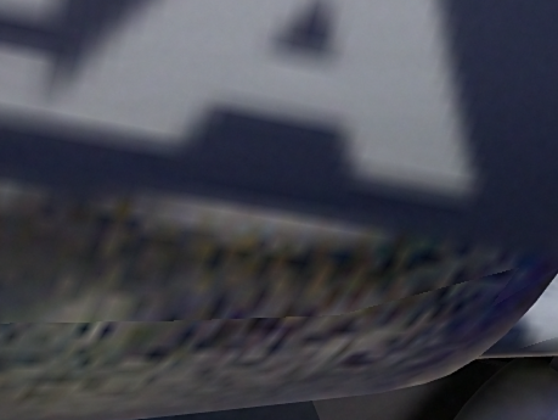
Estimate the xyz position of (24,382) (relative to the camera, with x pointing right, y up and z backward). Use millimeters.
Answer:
(-14, -10, -79)

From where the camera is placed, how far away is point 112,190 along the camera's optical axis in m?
0.072

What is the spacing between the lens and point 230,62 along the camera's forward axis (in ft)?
0.238

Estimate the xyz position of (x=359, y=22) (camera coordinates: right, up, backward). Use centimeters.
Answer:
(0.4, 1.0, -7.5)

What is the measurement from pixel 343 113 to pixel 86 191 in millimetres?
15

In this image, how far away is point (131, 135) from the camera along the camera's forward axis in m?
0.071

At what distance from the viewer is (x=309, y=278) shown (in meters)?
0.082

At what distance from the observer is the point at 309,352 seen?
87 millimetres

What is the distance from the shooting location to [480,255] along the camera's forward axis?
87 mm

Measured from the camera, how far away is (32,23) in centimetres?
6.7

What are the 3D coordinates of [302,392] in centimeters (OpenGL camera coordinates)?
(0.2, -1.2, -9.4)

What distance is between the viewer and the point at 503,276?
0.292 feet

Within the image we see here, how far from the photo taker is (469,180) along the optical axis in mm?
83

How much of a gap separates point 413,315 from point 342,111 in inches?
0.67
